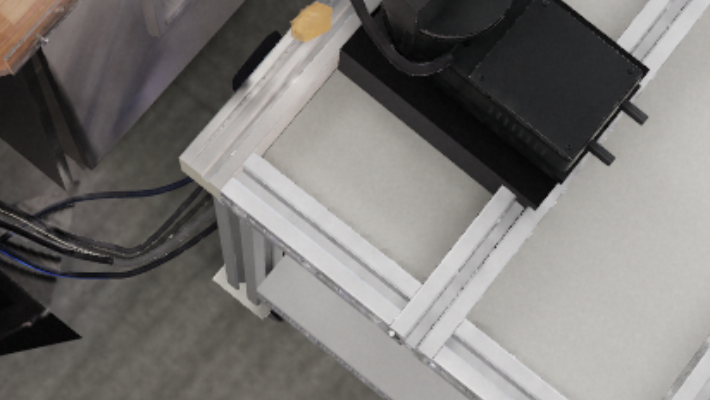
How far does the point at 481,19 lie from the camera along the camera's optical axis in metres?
1.091

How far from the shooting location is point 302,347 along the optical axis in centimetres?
165.6

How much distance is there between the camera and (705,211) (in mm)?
1217

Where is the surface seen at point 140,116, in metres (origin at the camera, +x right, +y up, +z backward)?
(-0.226, 0.088, -1.669)

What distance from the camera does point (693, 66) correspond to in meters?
1.243

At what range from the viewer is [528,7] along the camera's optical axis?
3.709 ft

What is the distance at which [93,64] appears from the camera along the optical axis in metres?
1.414

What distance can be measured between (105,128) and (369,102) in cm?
45.0

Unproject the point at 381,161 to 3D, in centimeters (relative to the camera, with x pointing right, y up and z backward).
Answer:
(2.1, 3.0, -121.3)

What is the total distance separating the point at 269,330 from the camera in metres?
1.658

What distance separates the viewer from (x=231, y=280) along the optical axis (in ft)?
5.051

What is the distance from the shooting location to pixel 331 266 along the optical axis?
1.152 m

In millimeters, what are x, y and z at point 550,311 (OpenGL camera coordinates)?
(149, -85, -1194)
